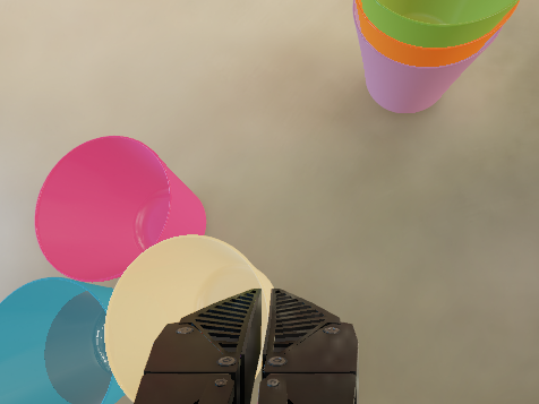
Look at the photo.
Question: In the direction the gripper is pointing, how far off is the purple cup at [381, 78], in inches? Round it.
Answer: 2

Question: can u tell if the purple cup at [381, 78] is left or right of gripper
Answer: right

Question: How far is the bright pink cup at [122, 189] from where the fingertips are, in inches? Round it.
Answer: 6

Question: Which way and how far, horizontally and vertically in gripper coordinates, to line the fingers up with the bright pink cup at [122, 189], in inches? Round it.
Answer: left 4 / up 2

